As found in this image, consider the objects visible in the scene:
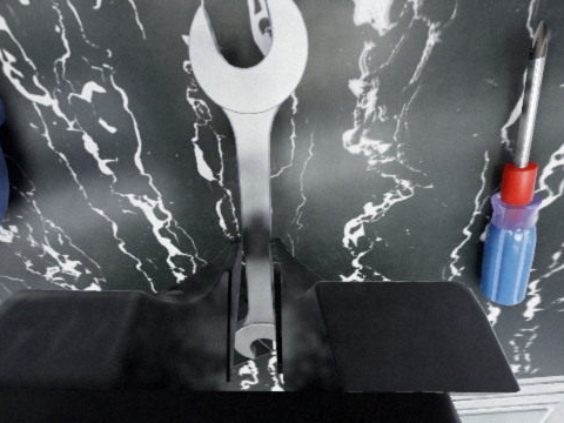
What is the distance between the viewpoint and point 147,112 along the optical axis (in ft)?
0.472

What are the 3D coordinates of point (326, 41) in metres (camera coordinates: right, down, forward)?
(0.023, -0.093, 0.135)

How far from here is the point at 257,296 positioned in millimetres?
160

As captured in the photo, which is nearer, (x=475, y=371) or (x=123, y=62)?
(x=475, y=371)

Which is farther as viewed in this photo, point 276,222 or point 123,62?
point 276,222

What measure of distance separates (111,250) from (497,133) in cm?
29.7

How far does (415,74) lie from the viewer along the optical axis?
14.8cm

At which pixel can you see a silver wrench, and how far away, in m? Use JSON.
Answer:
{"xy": [255, 94], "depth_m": 0.103}

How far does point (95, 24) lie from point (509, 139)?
25.7 cm

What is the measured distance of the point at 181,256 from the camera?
0.202 meters

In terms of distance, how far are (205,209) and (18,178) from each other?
0.444 ft

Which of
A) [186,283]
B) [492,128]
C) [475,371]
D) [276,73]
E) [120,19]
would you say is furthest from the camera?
[492,128]

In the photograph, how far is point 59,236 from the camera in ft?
0.601

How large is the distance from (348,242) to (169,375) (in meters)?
0.180

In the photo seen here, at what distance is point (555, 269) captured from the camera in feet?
0.774

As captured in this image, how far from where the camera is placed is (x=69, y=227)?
18.0cm

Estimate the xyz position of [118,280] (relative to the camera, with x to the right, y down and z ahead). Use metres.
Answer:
(-0.154, 0.064, 0.211)

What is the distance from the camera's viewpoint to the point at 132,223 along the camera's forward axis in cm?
18.2
